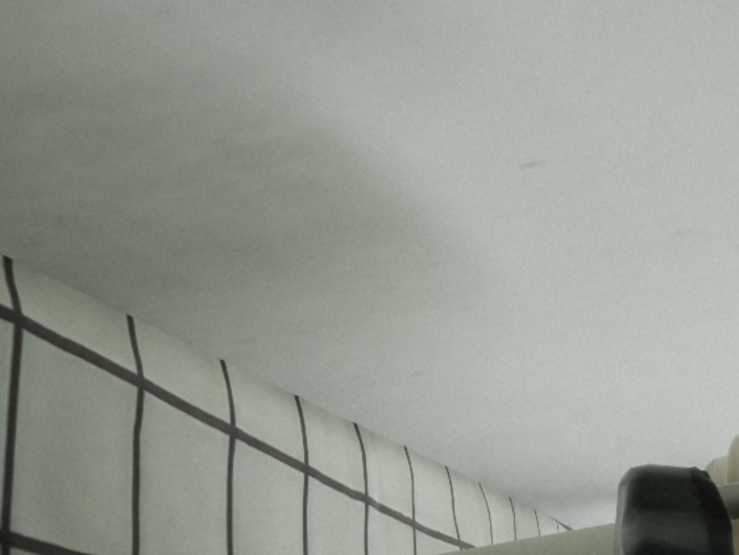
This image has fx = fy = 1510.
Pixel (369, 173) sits 26.8 cm from the camera.
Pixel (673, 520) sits 10.2 cm from the camera.
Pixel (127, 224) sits 27.7 cm from the camera.
